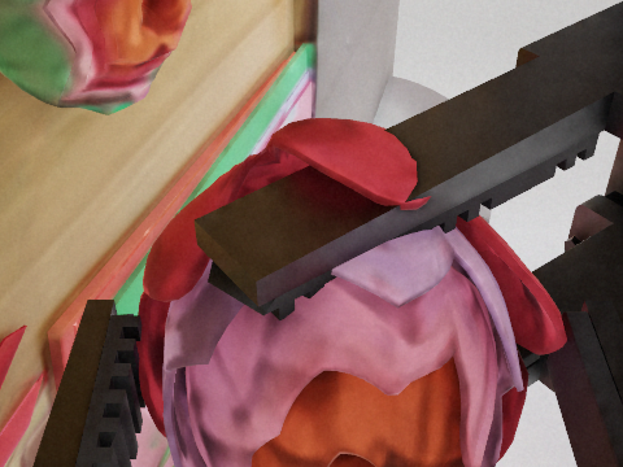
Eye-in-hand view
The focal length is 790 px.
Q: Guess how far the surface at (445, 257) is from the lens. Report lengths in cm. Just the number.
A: 9.1
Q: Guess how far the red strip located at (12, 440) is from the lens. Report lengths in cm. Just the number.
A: 22.9
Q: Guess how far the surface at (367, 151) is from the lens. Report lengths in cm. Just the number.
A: 9.0
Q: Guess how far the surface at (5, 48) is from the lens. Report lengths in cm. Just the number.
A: 16.5
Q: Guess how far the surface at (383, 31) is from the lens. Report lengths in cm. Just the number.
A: 71.1
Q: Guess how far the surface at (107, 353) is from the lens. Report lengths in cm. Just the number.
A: 9.9
